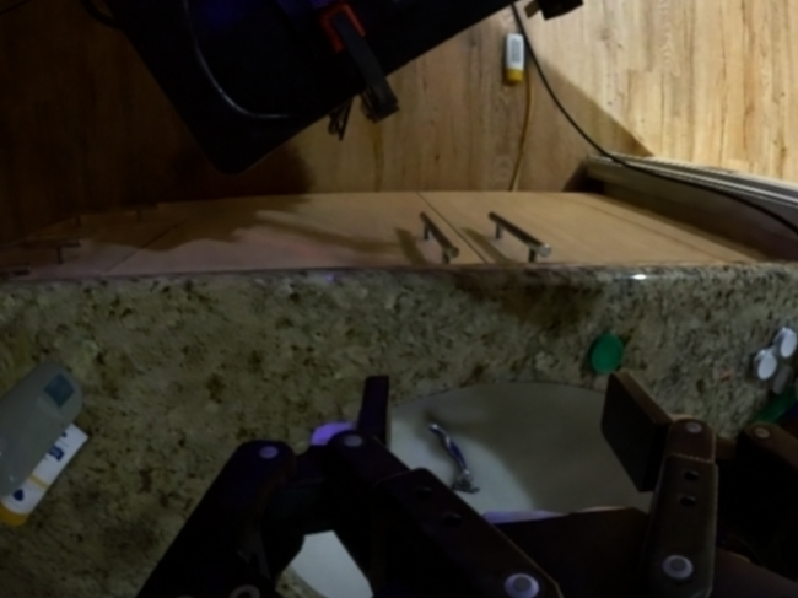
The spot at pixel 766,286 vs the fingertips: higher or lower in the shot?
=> Higher
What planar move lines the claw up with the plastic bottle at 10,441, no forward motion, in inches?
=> Left 11.9 in, down 4.1 in
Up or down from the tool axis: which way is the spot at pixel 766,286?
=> Down
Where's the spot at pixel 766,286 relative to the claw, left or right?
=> Right
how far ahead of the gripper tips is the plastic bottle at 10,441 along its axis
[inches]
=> 3.9 in
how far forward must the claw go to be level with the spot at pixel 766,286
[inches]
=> 10.7 in
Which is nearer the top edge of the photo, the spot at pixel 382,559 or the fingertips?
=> The fingertips
